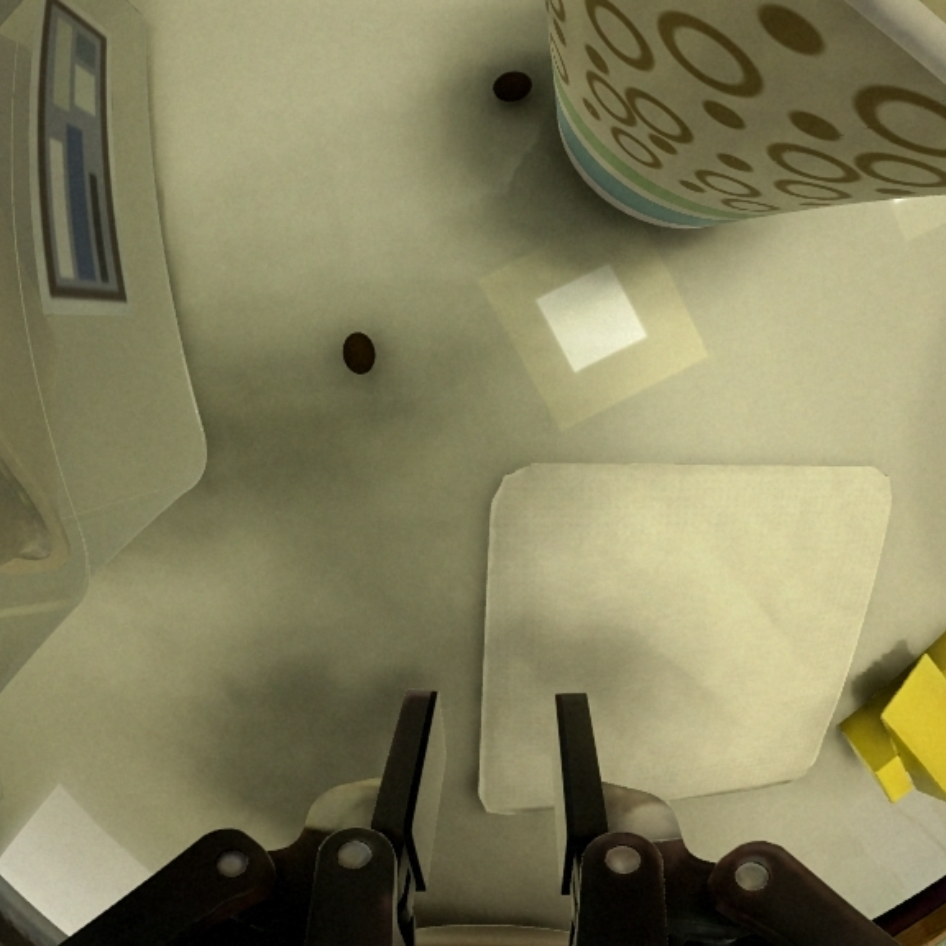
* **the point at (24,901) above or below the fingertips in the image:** below
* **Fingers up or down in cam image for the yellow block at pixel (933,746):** down
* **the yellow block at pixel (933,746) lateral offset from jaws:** right 15.0cm
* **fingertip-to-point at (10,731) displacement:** left 26.7cm, down 10.0cm and forward 3.9cm
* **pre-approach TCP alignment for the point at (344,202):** left 4.0cm and up 11.4cm
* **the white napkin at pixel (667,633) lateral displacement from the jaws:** right 4.9cm
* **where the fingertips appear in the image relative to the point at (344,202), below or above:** below
